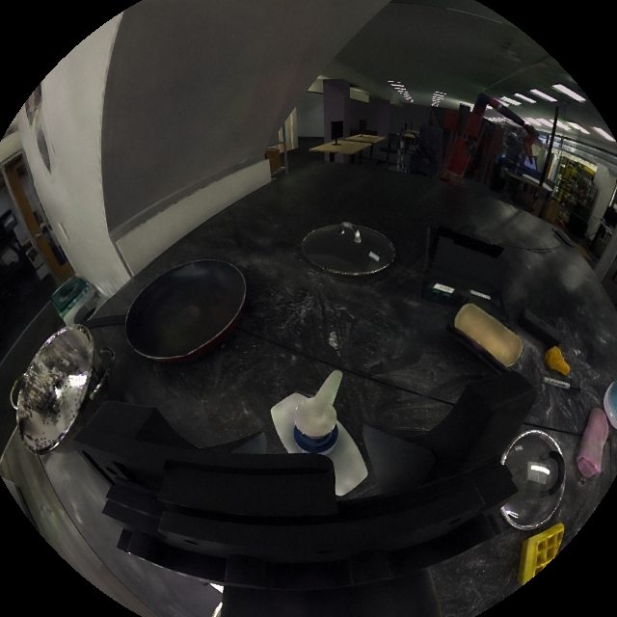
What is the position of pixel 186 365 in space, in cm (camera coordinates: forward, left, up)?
(37.5, 21.2, -10.0)

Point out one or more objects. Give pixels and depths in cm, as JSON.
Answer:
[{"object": "whiteboard eraser", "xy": [549, 330], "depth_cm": 34.6}, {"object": "glass lid", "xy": [332, 249], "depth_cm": 54.6}, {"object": "glasses case", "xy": [491, 331], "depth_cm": 36.7}, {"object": "metal colander", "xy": [75, 385], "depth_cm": 31.1}, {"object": "dark frying pan", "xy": [208, 294], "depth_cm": 49.5}]

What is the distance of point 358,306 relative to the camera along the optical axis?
18.03 inches

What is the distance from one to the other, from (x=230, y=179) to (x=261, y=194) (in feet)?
0.501

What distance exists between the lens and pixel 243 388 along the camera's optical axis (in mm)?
348

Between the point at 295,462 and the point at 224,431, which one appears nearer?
the point at 295,462

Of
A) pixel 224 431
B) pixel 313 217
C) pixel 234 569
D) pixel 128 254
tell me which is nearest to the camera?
pixel 234 569

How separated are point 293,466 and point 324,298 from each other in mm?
447

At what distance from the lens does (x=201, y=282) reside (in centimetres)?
52.4

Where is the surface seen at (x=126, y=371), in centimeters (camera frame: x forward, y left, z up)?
(36.2, 34.9, -12.1)

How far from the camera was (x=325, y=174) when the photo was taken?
1.106 m

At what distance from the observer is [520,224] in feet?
2.571

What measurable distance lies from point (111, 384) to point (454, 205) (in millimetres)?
1271

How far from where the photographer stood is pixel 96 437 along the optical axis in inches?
1.27

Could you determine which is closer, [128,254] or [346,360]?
[346,360]

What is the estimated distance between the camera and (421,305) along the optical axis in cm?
45.3

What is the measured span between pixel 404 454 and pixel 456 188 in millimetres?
1426

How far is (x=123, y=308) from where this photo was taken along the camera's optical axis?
48.2 centimetres
